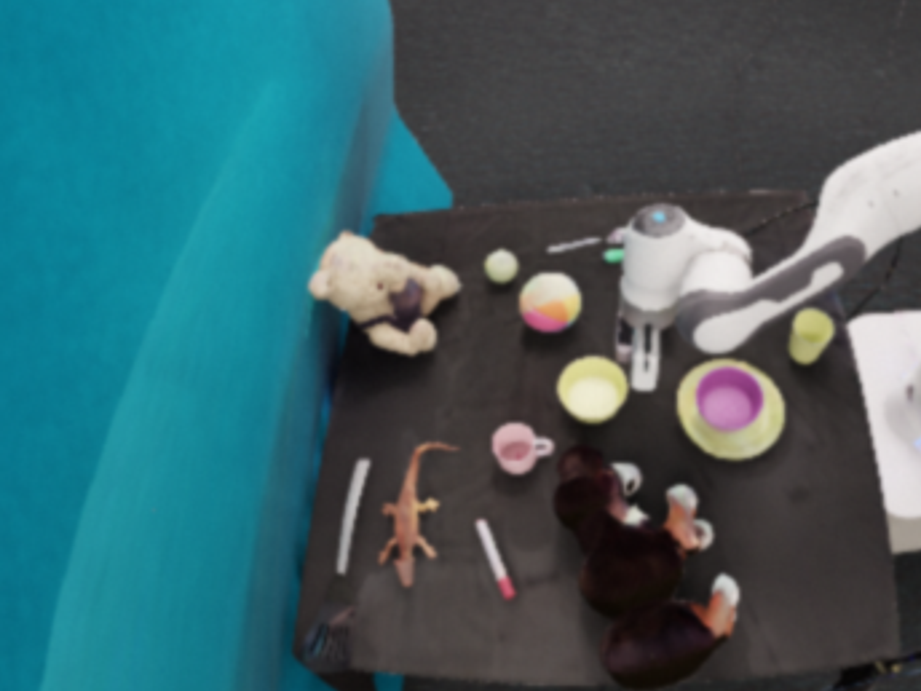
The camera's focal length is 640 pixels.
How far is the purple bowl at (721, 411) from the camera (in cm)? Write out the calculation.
Actual size: about 11.6 cm
Edges: (729, 366), (729, 433)
Size in pixels = 433 - 366 = 67 px
Distance = focal length * actual size / size in pixels = 640 * 11.6 / 67 = 110.8 cm
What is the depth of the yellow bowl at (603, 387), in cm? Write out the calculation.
Actual size: about 11.5 cm
Edges: (570, 410), (616, 364)
Size in pixels = sqrt((616 - 570)^2 + (410 - 364)^2) = 65 px
Distance = focal length * actual size / size in pixels = 640 * 11.5 / 65 = 113.2 cm
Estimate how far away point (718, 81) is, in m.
2.447
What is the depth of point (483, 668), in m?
0.887
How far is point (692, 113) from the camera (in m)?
2.348
